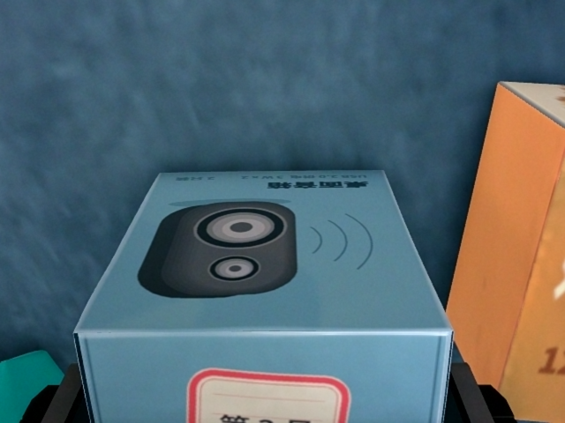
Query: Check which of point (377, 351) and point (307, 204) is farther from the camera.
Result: point (307, 204)
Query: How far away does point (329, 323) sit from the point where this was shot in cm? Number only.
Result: 11.2
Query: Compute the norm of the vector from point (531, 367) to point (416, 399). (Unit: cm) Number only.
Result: 5.5
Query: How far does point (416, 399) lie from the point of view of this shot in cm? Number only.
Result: 11.6
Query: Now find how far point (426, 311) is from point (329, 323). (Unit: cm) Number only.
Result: 1.9
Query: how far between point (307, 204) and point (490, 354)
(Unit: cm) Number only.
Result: 6.6
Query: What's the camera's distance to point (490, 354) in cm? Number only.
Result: 16.5
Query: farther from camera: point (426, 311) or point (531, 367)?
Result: point (531, 367)
